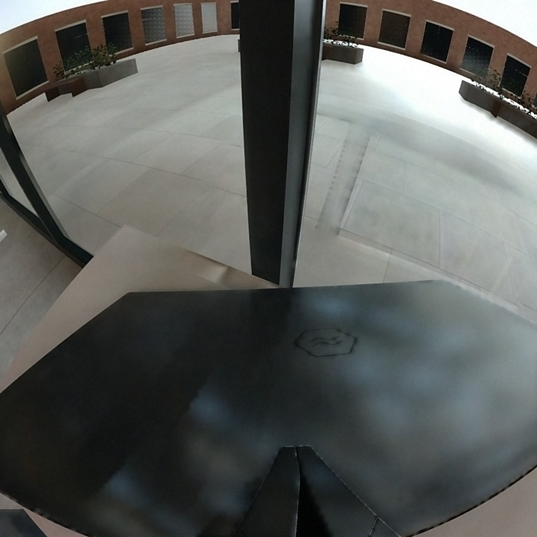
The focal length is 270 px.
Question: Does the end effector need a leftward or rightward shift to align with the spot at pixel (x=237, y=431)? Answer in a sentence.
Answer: Measured against the claw, the spot at pixel (x=237, y=431) lies left.

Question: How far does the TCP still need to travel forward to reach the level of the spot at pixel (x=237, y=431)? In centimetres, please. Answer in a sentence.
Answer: Depth-wise, along the approach, the spot at pixel (x=237, y=431) lies in front of the fingers by 2.3cm.

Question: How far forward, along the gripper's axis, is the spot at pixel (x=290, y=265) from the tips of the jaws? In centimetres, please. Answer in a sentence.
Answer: The fingertips would come level with the spot at pixel (x=290, y=265) after a forward move of 37.8cm.

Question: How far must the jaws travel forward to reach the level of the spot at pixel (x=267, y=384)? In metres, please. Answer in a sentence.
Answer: For the fingertips to be even with the spot at pixel (x=267, y=384), the arm must advance 0.055m.

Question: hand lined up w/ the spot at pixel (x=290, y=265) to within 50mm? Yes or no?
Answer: Yes.

